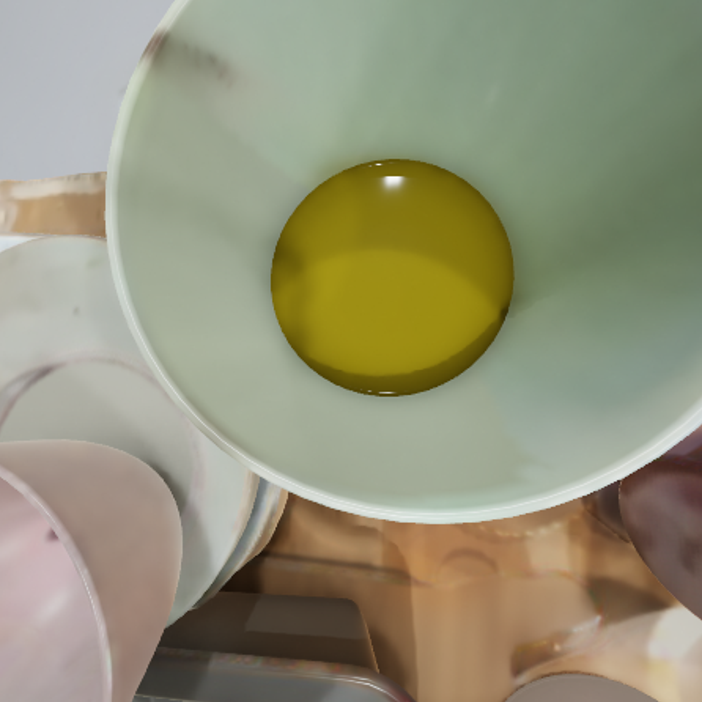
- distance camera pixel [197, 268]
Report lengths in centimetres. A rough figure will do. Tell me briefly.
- Approximately 5 centimetres.
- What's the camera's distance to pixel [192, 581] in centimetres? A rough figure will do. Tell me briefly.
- That's 9 centimetres.
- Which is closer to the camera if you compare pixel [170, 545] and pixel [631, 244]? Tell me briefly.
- The nearer one is pixel [631, 244].
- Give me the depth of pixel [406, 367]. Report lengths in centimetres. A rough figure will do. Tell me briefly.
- It's 7 centimetres away.
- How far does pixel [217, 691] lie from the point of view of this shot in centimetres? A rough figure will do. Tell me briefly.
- Around 8 centimetres.
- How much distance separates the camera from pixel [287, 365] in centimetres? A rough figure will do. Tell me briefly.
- Somewhere near 6 centimetres.
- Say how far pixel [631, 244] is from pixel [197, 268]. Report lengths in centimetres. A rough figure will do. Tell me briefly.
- About 8 centimetres, straight-line.
